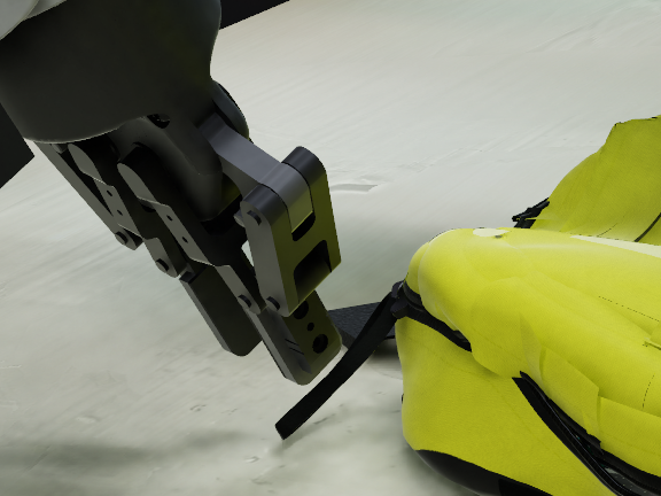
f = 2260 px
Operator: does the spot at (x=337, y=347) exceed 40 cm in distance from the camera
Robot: Yes
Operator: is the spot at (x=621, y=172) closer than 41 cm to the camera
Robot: No
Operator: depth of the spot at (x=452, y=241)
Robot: 72.9 cm
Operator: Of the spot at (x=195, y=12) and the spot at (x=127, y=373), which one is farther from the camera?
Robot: The spot at (x=127, y=373)
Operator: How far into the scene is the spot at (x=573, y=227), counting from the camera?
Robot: 81.7 cm
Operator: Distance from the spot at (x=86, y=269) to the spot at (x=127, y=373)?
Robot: 12.5 cm
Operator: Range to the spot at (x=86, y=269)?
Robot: 93.8 cm
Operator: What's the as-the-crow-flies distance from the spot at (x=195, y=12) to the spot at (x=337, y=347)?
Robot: 13.6 cm
